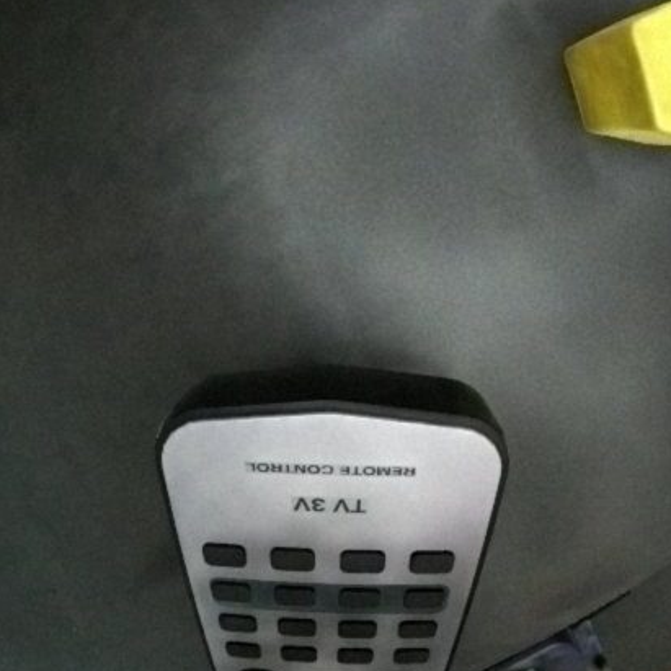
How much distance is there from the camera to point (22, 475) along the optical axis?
0.175 m

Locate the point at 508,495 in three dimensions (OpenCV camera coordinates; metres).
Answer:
(0.066, 0.059, 0.174)

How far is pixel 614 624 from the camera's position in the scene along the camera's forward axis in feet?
4.530

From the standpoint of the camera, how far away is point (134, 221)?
14.2cm

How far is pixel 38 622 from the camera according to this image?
0.210 meters

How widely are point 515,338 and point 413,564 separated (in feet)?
0.338

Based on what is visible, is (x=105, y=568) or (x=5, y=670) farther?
(x=5, y=670)

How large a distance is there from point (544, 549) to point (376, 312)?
4.94 inches

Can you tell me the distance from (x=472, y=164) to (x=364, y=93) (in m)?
0.036

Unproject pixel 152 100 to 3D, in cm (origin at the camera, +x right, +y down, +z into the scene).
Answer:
(-5.3, -7.0, 13.0)

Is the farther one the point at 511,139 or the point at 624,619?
the point at 624,619

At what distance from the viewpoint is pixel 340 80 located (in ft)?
0.422

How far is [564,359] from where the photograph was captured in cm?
15.5

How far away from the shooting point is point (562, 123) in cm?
13.0

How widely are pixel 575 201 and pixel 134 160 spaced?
0.132m

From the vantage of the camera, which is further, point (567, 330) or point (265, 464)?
point (567, 330)

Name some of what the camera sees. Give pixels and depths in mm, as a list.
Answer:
- yellow block (637, 71): 91 mm

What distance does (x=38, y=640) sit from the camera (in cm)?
21.7
